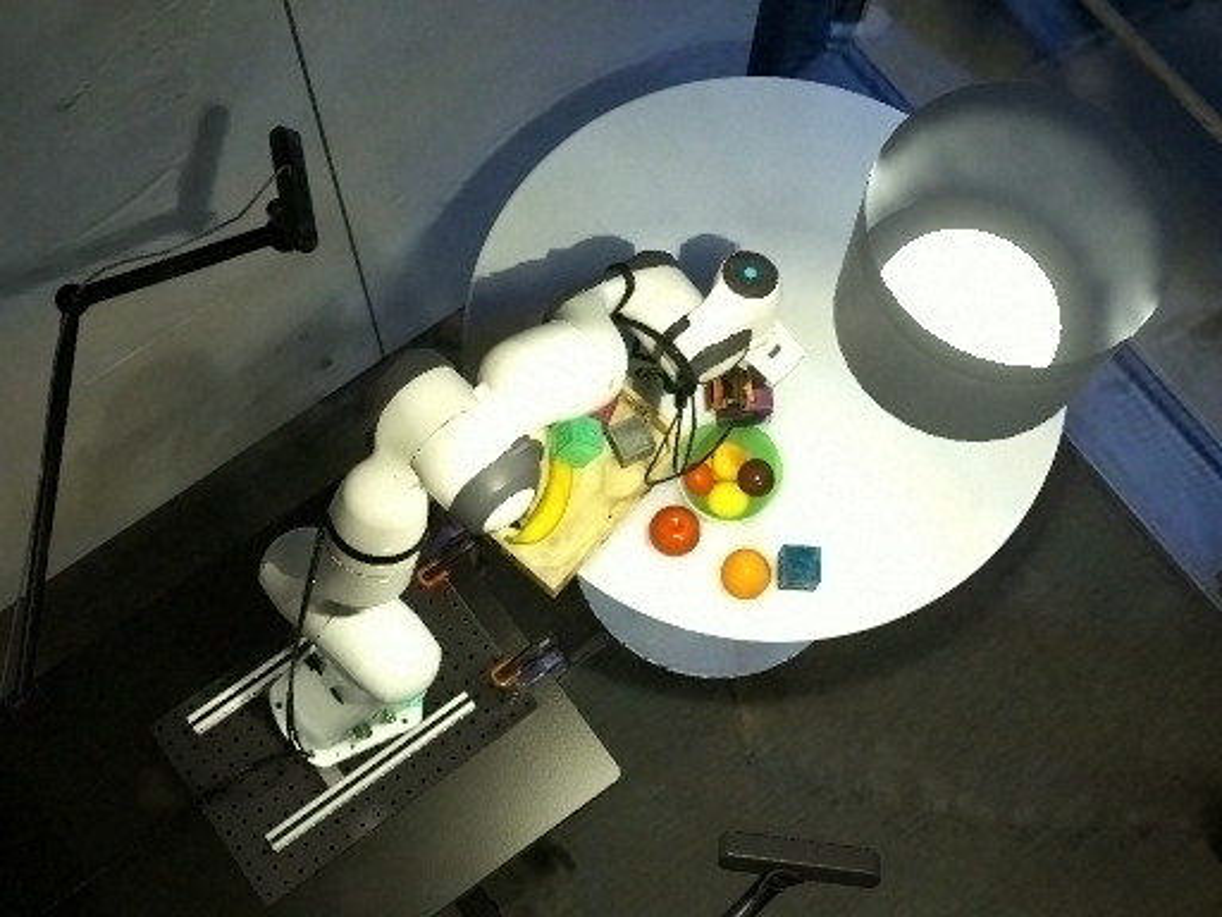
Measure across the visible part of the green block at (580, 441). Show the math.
Physical size ≈ 7.5 cm
Endpoints: (551, 441), (603, 441)
Size in the image = 603 − 551 = 52 px
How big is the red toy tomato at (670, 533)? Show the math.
Physical size ≈ 7.1 cm
Endpoints: (656, 549), (691, 513)
Size in the image = √((691 − 656)² + (549 − 513)²) = 50 px
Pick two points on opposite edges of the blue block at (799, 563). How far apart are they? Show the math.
Physical size ≈ 6.4 cm
Endpoints: (799, 544), (799, 589)
Size in the image = 589 − 544 = 45 px
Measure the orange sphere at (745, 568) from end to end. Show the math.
Physical size ≈ 7.2 cm
Endpoints: (745, 547), (745, 599)
Size in the image = 599 − 547 = 52 px
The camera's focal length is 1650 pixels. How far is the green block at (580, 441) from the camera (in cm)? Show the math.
Distance = focal length × physical size ÷ size in the image = 1650 × 7.5 ÷ 52 = 238.0 cm
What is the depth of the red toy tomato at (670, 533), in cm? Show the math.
Distance = focal length × physical size ÷ size in the image = 1650 × 7.1 ÷ 50 = 234.3 cm
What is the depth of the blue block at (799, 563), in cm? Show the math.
Distance = focal length × physical size ÷ size in the image = 1650 × 6.4 ÷ 45 = 234.7 cm
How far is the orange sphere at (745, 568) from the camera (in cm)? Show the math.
Distance = focal length × physical size ÷ size in the image = 1650 × 7.2 ÷ 52 = 228.5 cm
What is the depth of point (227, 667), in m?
2.34
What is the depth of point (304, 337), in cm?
326.2
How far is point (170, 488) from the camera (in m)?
3.44
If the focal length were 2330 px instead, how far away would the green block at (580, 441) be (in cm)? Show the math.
Distance = focal length × physical size ÷ size in the image = 2330 × 7.5 ÷ 52 = 336.1 cm
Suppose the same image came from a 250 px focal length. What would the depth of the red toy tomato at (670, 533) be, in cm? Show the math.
Distance = focal length × physical size ÷ size in the image = 250 × 7.1 ÷ 50 = 35.5 cm
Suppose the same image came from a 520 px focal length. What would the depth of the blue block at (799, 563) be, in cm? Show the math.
Distance = focal length × physical size ÷ size in the image = 520 × 6.4 ÷ 45 = 74.0 cm
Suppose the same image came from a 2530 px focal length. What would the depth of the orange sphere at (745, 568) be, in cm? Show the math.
Distance = focal length × physical size ÷ size in the image = 2530 × 7.2 ÷ 52 = 350.3 cm
